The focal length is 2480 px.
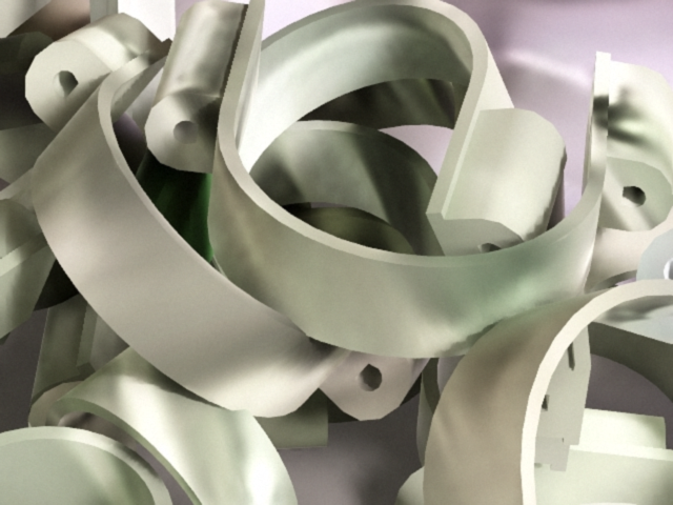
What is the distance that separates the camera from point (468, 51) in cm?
49.5

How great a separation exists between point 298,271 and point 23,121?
0.418 ft

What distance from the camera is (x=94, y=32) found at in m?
0.49

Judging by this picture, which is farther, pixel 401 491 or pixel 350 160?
pixel 350 160

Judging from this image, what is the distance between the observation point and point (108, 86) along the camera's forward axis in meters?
0.47

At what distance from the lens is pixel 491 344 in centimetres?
43.4

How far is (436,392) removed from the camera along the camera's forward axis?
0.51 metres

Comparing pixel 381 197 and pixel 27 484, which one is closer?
pixel 27 484

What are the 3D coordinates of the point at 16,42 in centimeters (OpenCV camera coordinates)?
(-6.9, -4.5, 53.7)

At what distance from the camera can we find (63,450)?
0.47 m

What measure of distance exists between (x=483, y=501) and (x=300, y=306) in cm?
5.9

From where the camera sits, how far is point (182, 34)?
488mm

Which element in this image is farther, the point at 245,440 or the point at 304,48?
the point at 304,48

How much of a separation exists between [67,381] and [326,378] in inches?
2.27

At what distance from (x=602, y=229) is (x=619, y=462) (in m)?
0.05

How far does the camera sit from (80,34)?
1.608 feet

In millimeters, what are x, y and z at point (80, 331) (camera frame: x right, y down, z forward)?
(-53, 16, 511)

